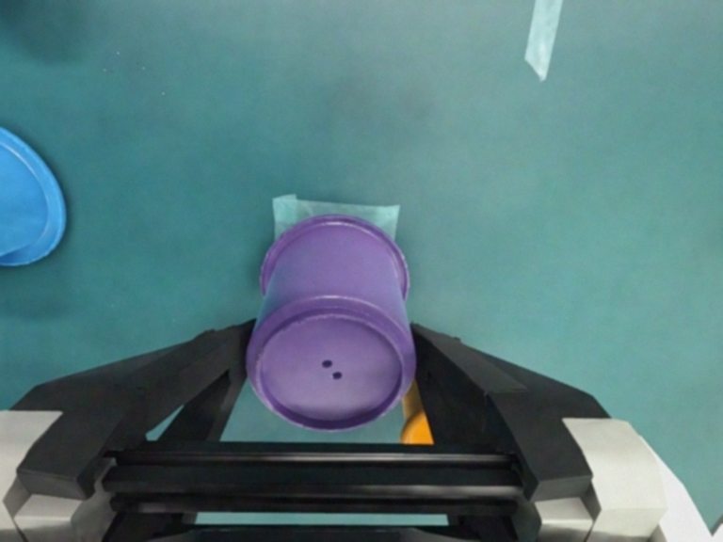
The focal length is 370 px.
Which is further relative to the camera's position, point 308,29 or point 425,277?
point 425,277

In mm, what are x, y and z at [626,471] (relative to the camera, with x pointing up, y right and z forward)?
(-38, 50, 71)

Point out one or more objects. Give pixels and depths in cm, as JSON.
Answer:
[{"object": "purple cup", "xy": [335, 284], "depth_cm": 12.5}]

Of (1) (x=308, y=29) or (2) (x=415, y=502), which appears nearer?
(2) (x=415, y=502)

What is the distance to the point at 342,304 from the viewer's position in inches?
4.73

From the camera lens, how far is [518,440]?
7.5cm

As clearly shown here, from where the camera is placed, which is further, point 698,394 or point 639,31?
point 698,394

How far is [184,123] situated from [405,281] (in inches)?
5.21

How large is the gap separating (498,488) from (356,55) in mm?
172

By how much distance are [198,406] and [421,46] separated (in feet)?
0.567

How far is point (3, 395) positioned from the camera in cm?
24.2

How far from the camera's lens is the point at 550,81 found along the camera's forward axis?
174 millimetres

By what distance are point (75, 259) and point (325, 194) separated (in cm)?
14.3

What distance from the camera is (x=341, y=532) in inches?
1.86

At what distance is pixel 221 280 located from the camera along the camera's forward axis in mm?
212

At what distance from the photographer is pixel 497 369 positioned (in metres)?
0.102

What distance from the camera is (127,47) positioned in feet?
0.540

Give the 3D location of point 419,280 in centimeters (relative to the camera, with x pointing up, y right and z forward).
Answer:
(-0.6, 3.4, 21.5)
